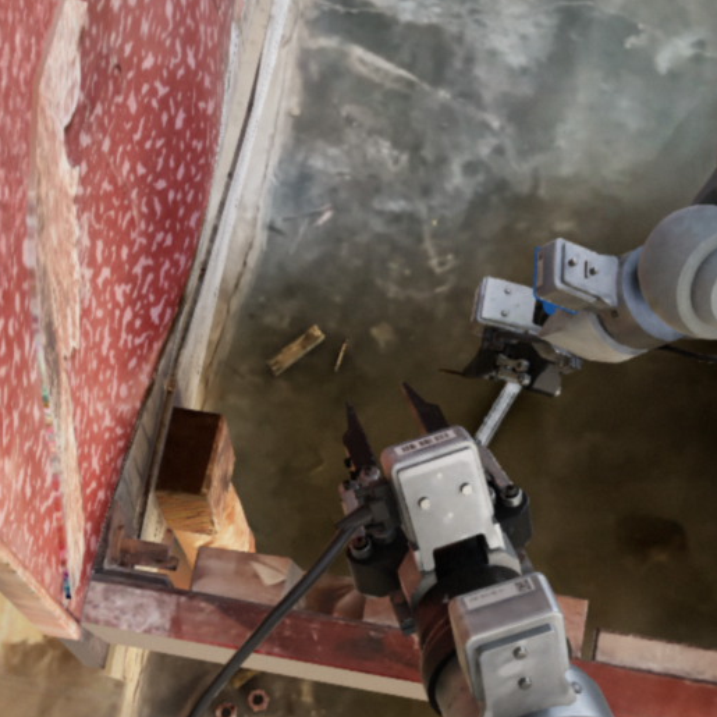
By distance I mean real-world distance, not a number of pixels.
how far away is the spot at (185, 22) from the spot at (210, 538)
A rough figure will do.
About 43cm.
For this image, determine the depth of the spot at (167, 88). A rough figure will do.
About 88cm.
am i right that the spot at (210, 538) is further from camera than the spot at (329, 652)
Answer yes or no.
Yes.
